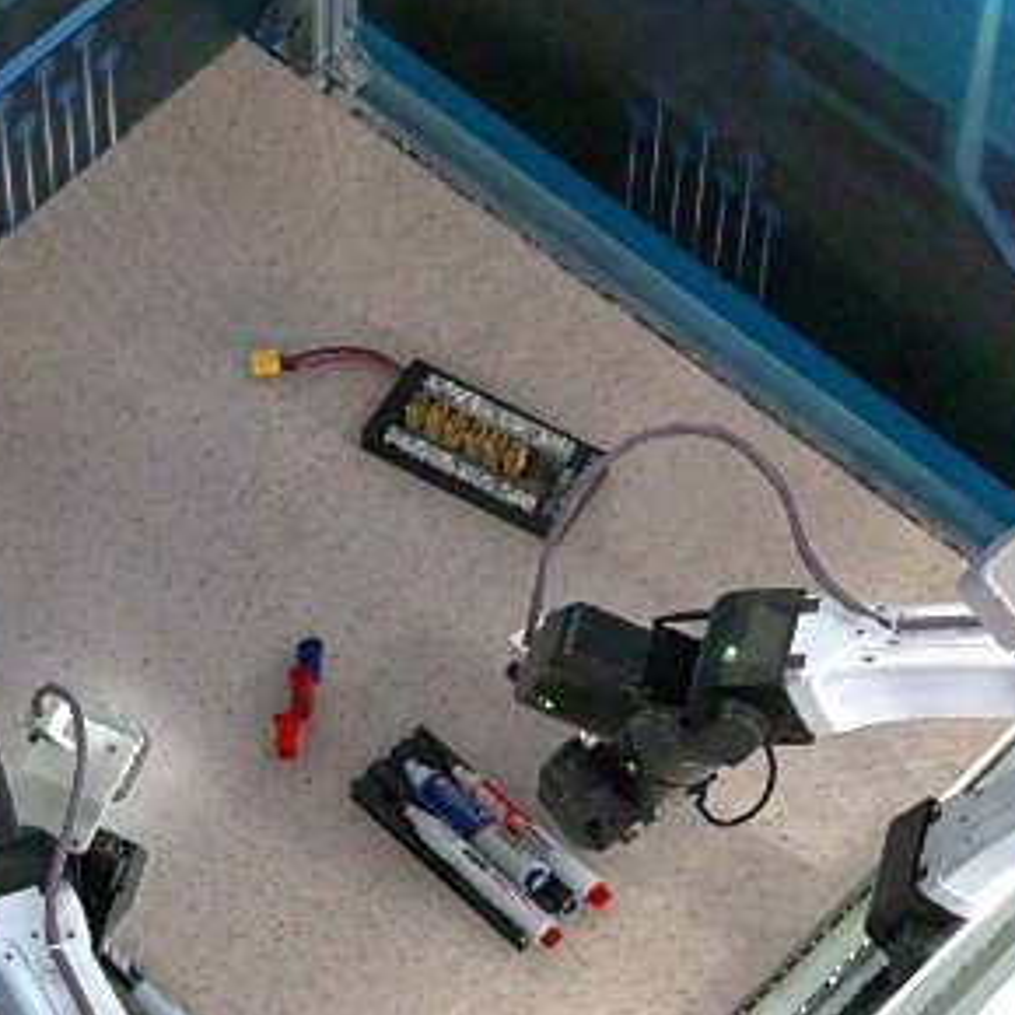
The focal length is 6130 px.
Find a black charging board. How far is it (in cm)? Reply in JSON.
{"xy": [435, 449], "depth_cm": 377.2}
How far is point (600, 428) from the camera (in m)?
3.812
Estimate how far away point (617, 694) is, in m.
3.371
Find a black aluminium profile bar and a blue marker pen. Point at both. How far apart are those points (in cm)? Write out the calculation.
Black aluminium profile bar: pixel (383, 782), depth ≈ 363.5 cm
Blue marker pen: pixel (512, 855), depth ≈ 359.3 cm
Difference across the image ≈ 8.9 cm
Depth difference = 363.5 - 359.3 = 4.2 cm
Total distance = √(difference across the image² + depth difference²) = √(8.9² + 4.2²) = 9.8 cm
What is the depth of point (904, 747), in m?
3.700
